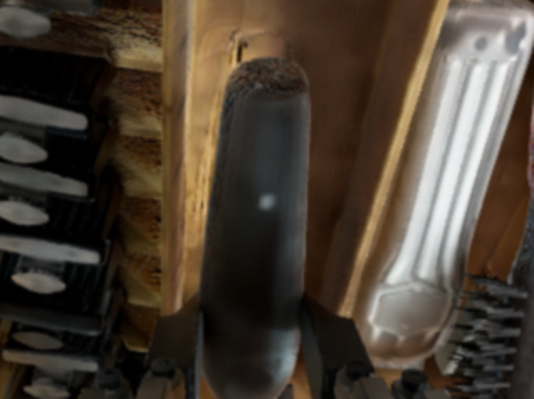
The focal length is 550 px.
Current distance from fingertips to the clipper guard at [31, 19]? (Unit: inches) approximately 4.6 inches
